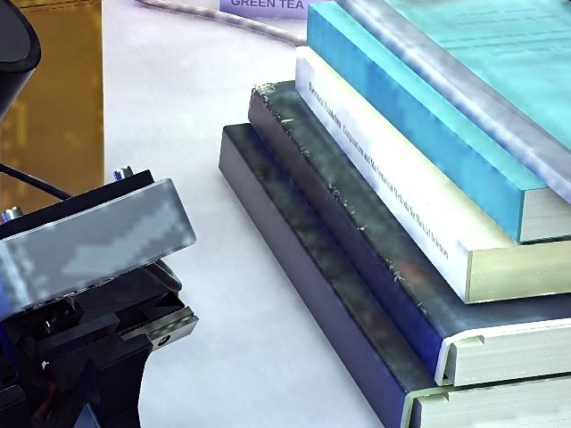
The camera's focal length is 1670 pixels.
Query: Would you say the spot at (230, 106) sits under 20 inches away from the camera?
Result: no
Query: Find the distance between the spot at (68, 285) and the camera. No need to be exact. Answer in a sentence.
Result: The spot at (68, 285) sits about 19 inches away.
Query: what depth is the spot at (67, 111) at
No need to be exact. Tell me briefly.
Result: 32 inches, roughly.
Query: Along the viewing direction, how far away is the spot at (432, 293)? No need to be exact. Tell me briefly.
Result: Somewhere near 26 inches.
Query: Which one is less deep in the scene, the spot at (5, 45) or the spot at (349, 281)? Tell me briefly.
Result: Should be the spot at (5, 45).
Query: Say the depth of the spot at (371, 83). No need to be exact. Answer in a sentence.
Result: The spot at (371, 83) sits about 30 inches away.
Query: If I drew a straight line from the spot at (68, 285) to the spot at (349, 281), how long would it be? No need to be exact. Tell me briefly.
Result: 10 inches
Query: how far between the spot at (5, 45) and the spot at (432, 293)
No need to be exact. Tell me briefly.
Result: Just about 8 inches.
